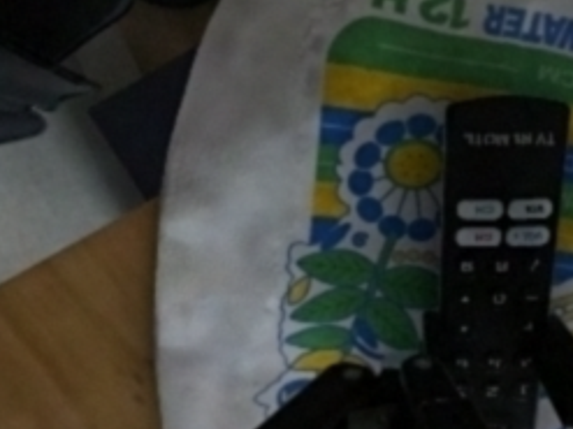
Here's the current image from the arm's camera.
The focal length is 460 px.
Question: Need the farther of pixel (x=151, y=188) and pixel (x=158, y=286) from the camera. Reply in plain English.
Answer: Pixel (x=151, y=188), I'd say.

Question: Is the gap between the camera and pixel (x=553, y=177) smaller than 3.4 inches? Return a boolean.
Answer: false

Question: Say which is nearer to the lens: pixel (x=513, y=214) or pixel (x=325, y=256). Reply in plain English.
Answer: Pixel (x=513, y=214) is closer to the camera.

Question: Pixel (x=110, y=307) vs pixel (x=288, y=274): how much deeper into the scene is the first? In inches, please. Reply in plain English.
Answer: It's 1.2 inches farther away.

Question: how far away is pixel (x=158, y=286) from pixel (x=513, y=214)
In inches, please. Reply in plain English.
Answer: ~5.1 inches

Question: Please estimate how far pixel (x=325, y=256) lies from pixel (x=110, y=307). In inches, please. Reply in plain English.
Answer: About 3.7 inches.

